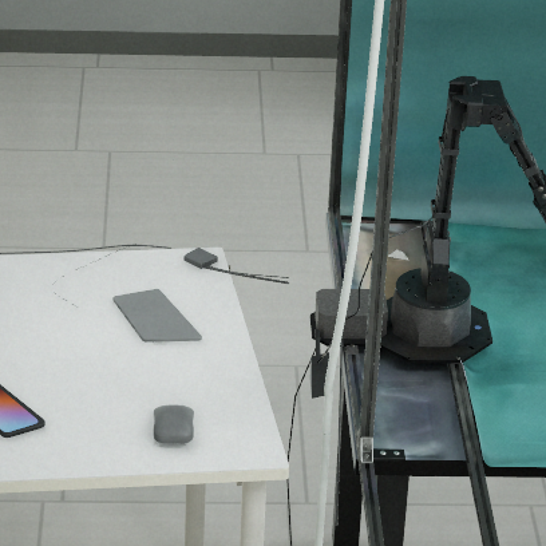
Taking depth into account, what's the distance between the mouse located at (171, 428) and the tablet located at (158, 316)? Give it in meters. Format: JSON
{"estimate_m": 0.35}
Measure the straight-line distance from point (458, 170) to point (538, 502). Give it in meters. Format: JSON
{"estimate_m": 0.89}
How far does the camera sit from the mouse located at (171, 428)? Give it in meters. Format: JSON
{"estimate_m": 3.24}
